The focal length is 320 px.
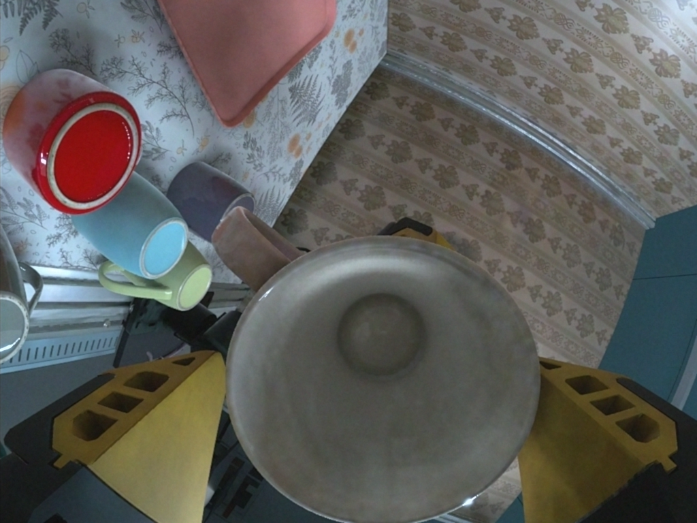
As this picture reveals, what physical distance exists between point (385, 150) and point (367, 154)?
0.047 metres

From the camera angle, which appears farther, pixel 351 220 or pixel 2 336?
pixel 351 220

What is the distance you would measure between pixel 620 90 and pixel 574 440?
2.482 ft

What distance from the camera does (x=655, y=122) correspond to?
0.424 meters

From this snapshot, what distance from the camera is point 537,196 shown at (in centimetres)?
73.6

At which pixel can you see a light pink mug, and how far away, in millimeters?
(328, 374), 147 millimeters

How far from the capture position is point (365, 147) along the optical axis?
2.562 ft

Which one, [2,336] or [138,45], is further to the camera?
[138,45]

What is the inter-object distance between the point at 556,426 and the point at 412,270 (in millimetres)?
69

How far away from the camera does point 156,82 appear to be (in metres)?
0.235

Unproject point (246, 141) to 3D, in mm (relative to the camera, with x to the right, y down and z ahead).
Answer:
(-151, -178, 439)

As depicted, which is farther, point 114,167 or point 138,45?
point 138,45

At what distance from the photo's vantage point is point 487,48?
0.581 meters

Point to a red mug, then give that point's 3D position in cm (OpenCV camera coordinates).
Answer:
[62,162], at (-16.4, -5.7, 12.7)

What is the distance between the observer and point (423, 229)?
0.567ft

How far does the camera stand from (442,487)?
0.250ft

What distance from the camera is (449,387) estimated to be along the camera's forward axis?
12.4cm

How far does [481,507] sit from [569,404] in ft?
3.119

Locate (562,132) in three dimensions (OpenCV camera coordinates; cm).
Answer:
(56.9, -34.3, 67.8)
